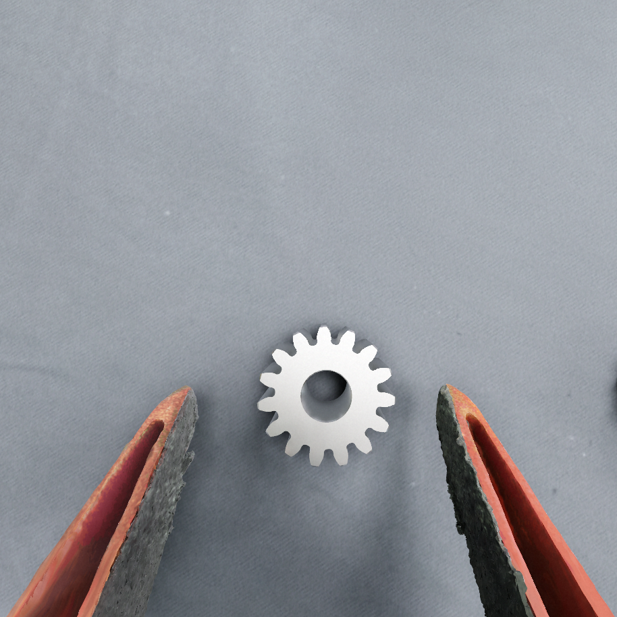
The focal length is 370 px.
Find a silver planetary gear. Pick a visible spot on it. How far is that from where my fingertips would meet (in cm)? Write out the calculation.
Where the fingertips would meet: at (315, 414), depth ≈ 10.9 cm
Silver planetary gear: at (285, 381), depth ≈ 11.3 cm
Ahead = object depth − fingertip depth = 11.3 − 10.9 = 0.4 cm
Right of the fingertips ≈ -0.9 cm
Down from the fingertips ≈ -0.8 cm
Total distance = √(ahead² + right² + down²) = √(0.4² + (-0.9)² + (-0.8)²) = 1.3 cm
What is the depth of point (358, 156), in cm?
14.5
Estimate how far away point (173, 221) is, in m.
0.143
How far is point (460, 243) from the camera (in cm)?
14.2
